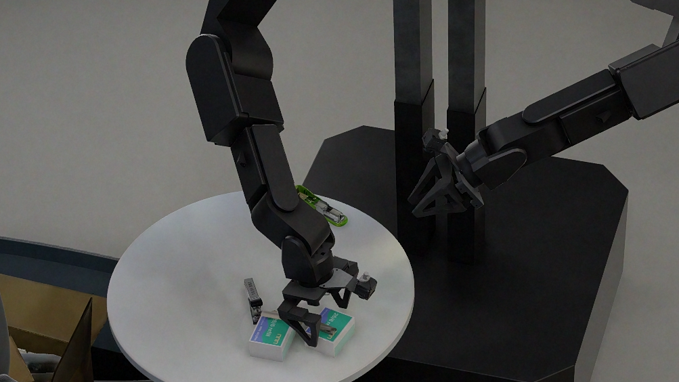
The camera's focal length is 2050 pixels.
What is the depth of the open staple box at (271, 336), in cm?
317.8
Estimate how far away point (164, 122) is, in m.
4.47
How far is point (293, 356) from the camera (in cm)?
318.8
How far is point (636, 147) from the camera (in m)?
4.37
